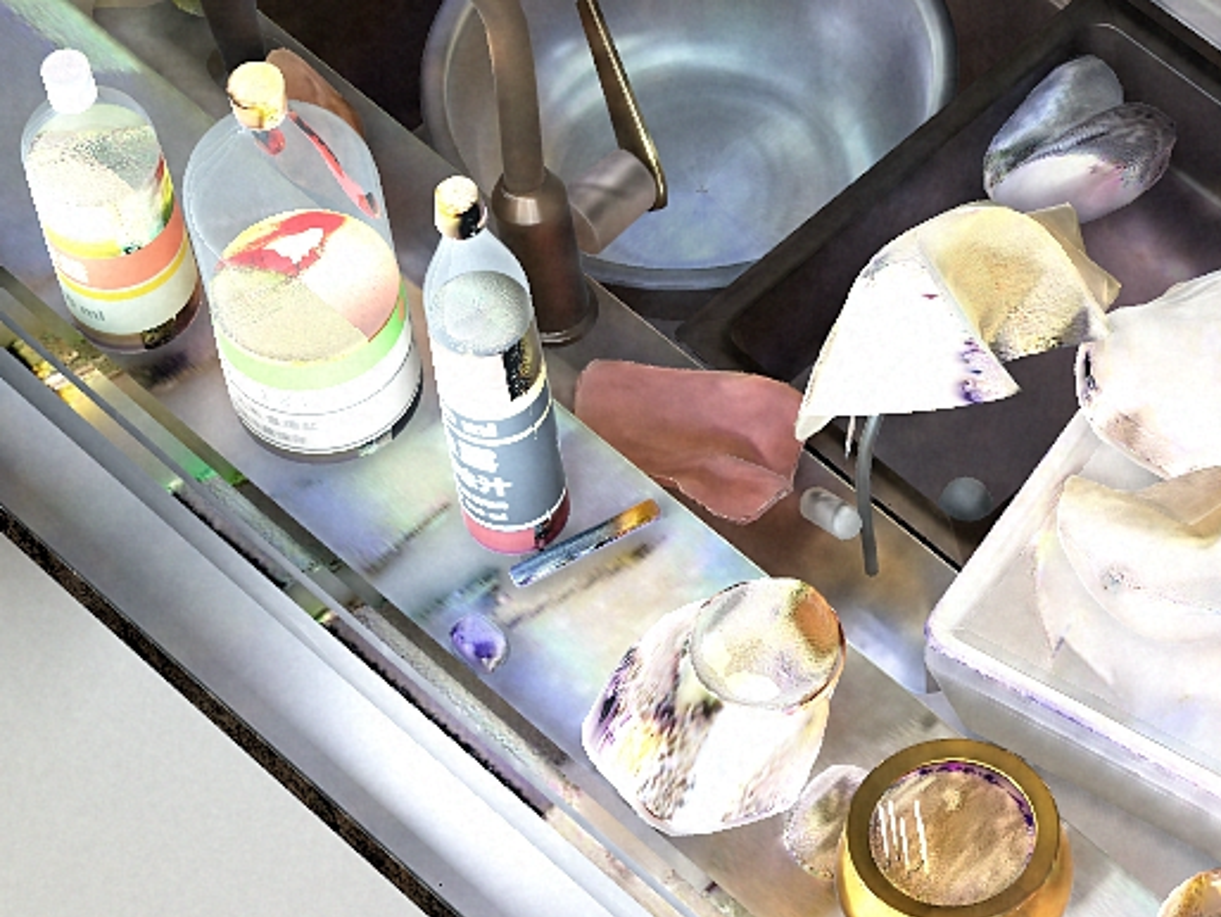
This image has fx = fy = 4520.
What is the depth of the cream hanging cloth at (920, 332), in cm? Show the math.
Real size ≈ 16.8 cm
Opposite edges: (805, 390), (1085, 250)
Size in pixels = √((1085 − 805)² + (390 − 250)²) = 313 px
Distance = focal length × real size / size in pixels = 4520 × 16.8 / 313 = 242.6 cm
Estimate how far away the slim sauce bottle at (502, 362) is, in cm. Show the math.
Real size ≈ 5.4 cm
Opposite edges: (437, 375), (543, 354)
Size in pixels = √((543 − 437)² + (375 − 354)²) = 108 px
Distance = focal length × real size / size in pixels = 4520 × 5.4 / 108 = 226.0 cm
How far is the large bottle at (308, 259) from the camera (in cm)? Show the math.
Real size ≈ 9.7 cm
Opposite edges: (204, 285), (391, 239)
Size in pixels = √((391 − 204)² + (285 − 239)²) = 193 px
Distance = focal length × real size / size in pixels = 4520 × 9.7 / 193 = 227.2 cm
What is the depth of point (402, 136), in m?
2.656
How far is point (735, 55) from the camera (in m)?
2.942
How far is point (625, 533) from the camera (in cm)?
235.2
